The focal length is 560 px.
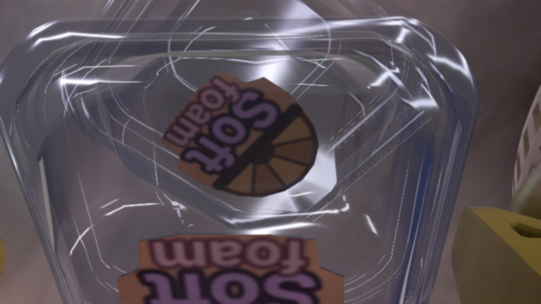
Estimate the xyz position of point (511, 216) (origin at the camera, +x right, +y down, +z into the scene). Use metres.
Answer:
(0.040, 0.011, 0.093)

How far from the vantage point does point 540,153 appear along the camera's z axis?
0.450 feet

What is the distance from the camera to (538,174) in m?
0.117

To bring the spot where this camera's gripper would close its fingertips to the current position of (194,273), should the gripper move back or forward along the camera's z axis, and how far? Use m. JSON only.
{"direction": "back", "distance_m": 0.023}

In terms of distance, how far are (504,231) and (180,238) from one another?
0.164ft

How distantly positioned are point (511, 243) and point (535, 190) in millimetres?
42

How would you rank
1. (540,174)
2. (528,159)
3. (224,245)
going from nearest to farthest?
(224,245) < (540,174) < (528,159)

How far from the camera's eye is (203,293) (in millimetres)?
83

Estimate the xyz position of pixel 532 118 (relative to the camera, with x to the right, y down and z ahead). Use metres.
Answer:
(0.071, -0.009, 0.152)

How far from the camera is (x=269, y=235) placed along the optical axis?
76 mm

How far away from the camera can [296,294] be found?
8.3 centimetres

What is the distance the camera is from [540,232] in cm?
8.8

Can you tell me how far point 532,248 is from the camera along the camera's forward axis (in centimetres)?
8.1

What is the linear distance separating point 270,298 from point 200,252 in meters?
0.014

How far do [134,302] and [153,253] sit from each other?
0.011 metres

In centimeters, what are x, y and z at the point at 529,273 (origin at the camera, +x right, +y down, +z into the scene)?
(3.5, 1.7, 7.6)

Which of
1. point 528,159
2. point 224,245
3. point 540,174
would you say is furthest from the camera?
point 528,159

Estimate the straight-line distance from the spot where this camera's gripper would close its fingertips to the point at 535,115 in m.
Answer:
0.097

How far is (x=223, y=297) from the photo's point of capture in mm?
84

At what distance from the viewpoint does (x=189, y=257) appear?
7.8 centimetres

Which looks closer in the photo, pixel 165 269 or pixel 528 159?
pixel 165 269

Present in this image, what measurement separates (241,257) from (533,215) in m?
0.076

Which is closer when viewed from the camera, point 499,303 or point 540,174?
point 499,303

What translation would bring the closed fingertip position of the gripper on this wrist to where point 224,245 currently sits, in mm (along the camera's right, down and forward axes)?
(2, -1, -26)

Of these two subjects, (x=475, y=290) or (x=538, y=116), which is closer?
(x=475, y=290)
